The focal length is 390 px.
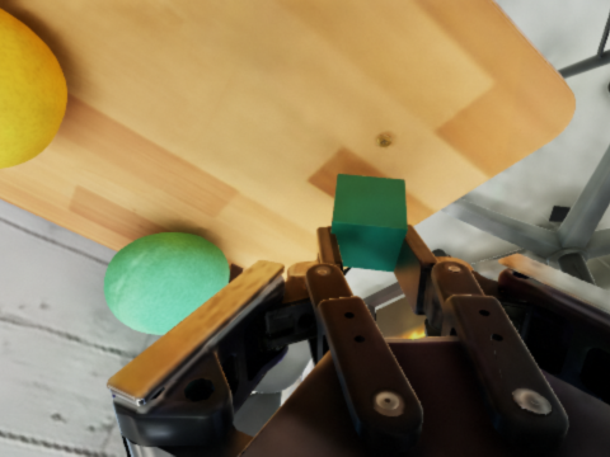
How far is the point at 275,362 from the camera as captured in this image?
0.12 m

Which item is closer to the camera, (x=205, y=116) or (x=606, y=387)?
(x=606, y=387)

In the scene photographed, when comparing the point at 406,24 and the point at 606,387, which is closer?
the point at 606,387

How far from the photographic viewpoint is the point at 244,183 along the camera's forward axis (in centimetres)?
20.6

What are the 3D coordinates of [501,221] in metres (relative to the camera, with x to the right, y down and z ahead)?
(0.423, -0.015, 0.846)

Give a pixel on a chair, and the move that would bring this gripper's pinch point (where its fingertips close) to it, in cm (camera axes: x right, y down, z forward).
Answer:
[553, 248], offset (51.7, 3.7, 69.1)

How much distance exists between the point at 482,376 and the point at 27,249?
26.0 cm

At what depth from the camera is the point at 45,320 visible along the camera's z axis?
22.2cm

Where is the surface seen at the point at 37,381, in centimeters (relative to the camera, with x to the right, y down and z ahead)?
(-14.7, 8.4, 20.6)

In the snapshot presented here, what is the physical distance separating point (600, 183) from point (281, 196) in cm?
78.1

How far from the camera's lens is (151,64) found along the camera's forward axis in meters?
0.16

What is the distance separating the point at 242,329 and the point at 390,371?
0.136 feet

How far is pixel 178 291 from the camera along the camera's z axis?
202 mm

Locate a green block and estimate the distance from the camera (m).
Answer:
[370, 224], 0.150 m

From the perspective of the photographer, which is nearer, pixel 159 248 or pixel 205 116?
pixel 205 116

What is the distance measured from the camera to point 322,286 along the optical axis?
0.11 m

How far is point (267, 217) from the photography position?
0.23 meters

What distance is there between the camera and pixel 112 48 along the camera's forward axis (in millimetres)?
157
